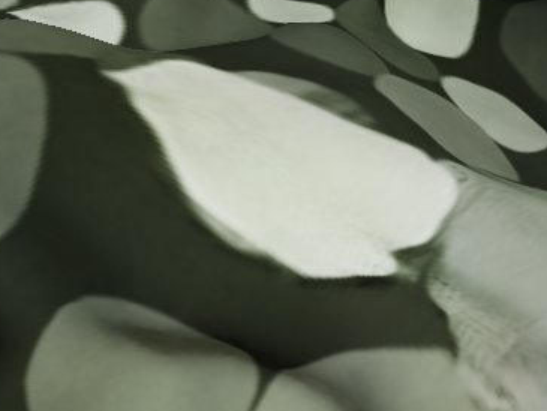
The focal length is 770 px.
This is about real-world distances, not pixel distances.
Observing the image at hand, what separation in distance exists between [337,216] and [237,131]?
0.136 ft

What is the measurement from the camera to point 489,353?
0.213m

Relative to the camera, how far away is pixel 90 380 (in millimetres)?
253

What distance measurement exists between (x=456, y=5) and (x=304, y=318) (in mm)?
289

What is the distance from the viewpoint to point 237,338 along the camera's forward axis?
0.231 m

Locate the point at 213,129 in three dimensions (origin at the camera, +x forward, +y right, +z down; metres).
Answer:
(0.233, -0.018, -0.023)

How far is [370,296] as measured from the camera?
221 millimetres

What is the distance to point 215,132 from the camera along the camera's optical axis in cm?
23.3

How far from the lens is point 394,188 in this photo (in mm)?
251

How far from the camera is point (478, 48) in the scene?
1.478 ft

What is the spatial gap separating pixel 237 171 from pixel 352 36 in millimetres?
162

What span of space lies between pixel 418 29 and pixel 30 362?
0.295 meters

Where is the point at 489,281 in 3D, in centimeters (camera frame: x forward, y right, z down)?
(23.5, 6.7, 2.4)

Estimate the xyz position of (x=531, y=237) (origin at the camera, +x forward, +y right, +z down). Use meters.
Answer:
(0.246, 0.084, 0.010)

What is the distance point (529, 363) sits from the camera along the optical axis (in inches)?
8.59

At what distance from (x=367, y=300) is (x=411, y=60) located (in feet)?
0.675

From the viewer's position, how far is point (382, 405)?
0.713 ft

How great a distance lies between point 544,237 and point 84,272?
0.147 meters
